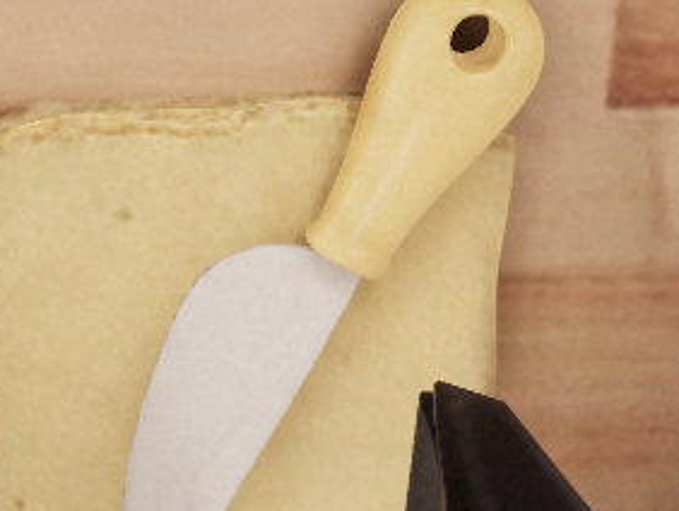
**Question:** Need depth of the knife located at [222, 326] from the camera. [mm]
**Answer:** 279

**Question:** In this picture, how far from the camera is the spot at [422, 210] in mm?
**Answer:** 272

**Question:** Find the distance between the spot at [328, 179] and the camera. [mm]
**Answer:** 279

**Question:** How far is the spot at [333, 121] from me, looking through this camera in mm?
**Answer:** 275

